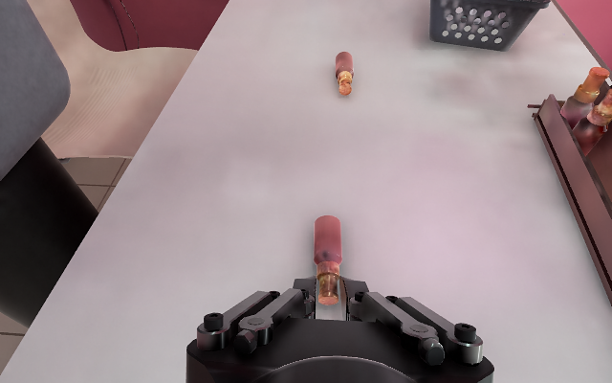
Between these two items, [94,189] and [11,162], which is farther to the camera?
[94,189]

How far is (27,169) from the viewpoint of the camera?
0.28m

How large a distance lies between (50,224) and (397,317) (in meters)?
0.32

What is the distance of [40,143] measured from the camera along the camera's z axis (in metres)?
0.30

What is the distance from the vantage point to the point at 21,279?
0.31 m

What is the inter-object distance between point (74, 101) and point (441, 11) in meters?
1.01

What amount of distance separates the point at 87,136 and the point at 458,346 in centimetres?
97.4

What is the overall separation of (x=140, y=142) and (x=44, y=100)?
0.57 metres

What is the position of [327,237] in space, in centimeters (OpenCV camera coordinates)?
(1.4, 3.0, 23.2)

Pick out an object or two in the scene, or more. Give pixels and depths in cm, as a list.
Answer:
- black plastic basket [439,11]: 39.2 cm
- small bottle [322,227]: 23.8 cm

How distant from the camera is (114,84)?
1.05 meters

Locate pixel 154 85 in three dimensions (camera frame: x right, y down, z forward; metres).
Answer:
(-0.417, -0.291, 0.979)

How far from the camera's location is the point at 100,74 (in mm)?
1075

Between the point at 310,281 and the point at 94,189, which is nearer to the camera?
the point at 310,281

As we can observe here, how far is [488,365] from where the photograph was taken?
10.5 centimetres

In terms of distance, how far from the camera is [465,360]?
0.338 ft

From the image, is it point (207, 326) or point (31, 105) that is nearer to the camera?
point (207, 326)

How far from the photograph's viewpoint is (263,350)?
4.26 inches
